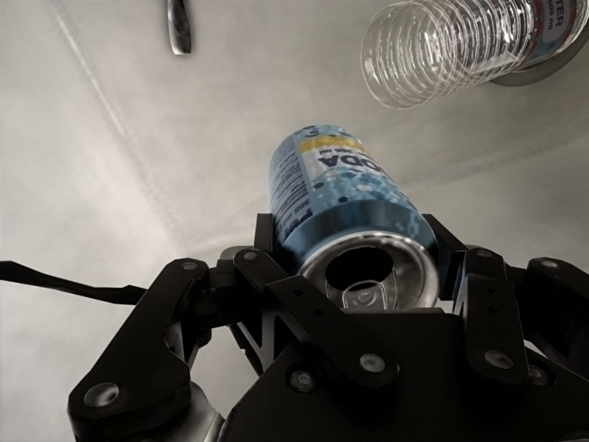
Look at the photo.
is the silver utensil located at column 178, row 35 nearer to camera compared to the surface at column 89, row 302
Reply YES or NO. NO.
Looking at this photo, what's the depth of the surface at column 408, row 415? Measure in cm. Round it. Around 7 centimetres.
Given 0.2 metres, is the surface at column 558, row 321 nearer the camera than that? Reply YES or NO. YES.
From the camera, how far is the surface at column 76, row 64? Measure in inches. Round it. Around 11 inches.
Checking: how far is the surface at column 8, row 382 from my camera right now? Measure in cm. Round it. Around 16 centimetres.
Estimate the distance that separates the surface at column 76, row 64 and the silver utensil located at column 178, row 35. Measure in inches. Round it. Around 3 inches.
